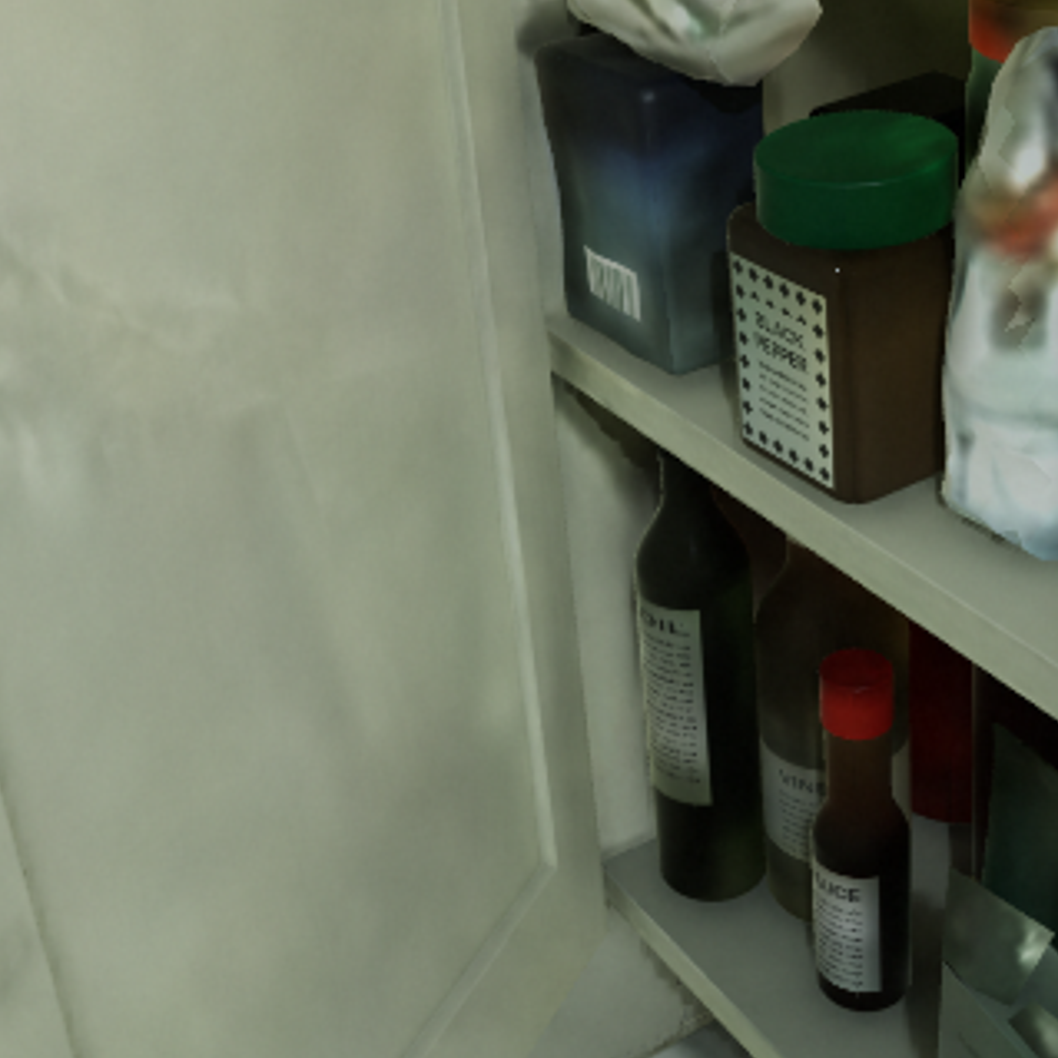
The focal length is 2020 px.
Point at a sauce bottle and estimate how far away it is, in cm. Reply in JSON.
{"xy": [857, 817], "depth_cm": 86.8}
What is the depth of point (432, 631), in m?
0.816
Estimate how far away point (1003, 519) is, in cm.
67.6
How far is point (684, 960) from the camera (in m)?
0.961
